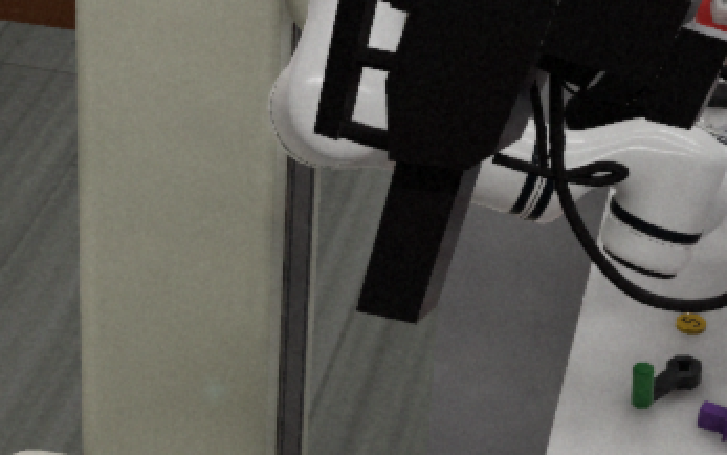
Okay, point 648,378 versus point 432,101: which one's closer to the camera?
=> point 432,101
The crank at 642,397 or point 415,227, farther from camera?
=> crank at 642,397
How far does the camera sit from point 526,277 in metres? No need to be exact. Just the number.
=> 2.6
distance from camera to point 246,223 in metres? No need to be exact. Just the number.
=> 1.7
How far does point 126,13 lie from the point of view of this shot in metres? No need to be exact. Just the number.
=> 1.6
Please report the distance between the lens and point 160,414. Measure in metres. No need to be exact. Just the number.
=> 1.8
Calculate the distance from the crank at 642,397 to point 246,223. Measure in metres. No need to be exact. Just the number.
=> 0.3
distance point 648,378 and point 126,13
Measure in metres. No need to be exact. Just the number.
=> 0.5
